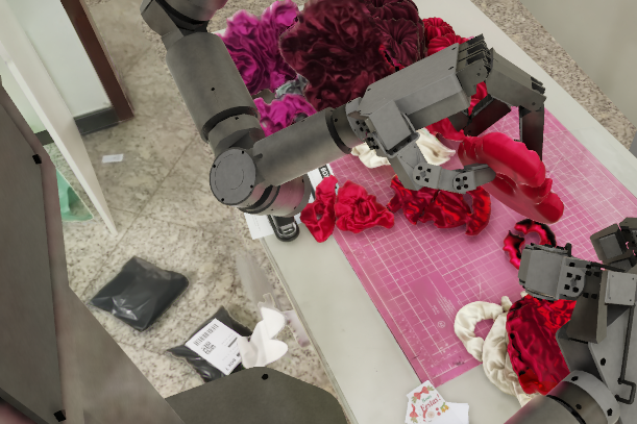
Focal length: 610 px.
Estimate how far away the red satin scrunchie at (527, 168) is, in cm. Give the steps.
True span ≈ 11.5 cm
Edge pixels: (466, 135), (562, 213)
Span in the image = √((562 − 466)² + (213 − 135)²) = 124 px
Depth = focal length × true span ÷ span in the image = 610 × 11.5 ÷ 124 = 56.6 cm
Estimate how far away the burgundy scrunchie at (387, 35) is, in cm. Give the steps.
True span ≈ 8.6 cm
Edge pixels: (366, 47), (420, 43)
Span in the image = √((420 − 366)² + (47 − 43)²) = 54 px
Depth = focal length × true span ÷ span in the image = 610 × 8.6 ÷ 54 = 97.1 cm
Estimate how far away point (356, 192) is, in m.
0.939
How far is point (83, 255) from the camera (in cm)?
180.5
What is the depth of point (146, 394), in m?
0.638
